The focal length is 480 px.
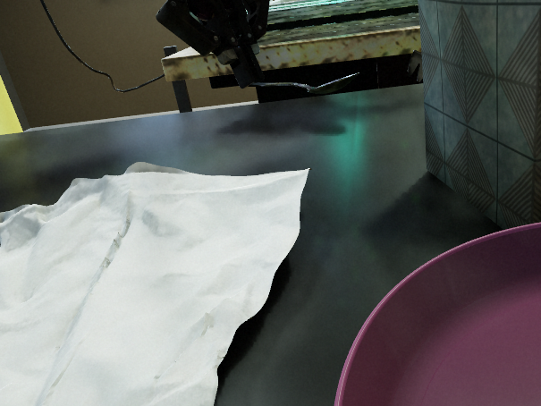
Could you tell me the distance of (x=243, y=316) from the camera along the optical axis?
17.7 cm

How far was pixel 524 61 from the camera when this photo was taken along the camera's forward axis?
17.4 cm

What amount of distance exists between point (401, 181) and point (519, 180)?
9.8cm

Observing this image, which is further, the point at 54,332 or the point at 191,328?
the point at 54,332

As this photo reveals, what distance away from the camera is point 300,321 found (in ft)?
0.617

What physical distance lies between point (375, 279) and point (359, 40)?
43.0cm

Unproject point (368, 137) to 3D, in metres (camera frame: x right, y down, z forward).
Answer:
(0.079, -0.053, 0.381)

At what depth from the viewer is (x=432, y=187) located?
0.277 metres

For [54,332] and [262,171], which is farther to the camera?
[262,171]

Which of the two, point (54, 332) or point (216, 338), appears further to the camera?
point (54, 332)

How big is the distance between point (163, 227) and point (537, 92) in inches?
7.22

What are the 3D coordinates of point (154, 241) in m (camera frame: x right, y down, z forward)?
(-0.057, 0.019, 0.250)

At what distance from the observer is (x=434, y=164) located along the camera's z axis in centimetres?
28.5

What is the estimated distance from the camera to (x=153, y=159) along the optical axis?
419mm

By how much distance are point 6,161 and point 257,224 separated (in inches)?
13.79

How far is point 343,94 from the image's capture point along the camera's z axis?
1.749 feet

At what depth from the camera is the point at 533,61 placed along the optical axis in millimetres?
169

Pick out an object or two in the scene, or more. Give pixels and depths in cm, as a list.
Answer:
- silver metal spoon [330, 88]: 41.2 cm
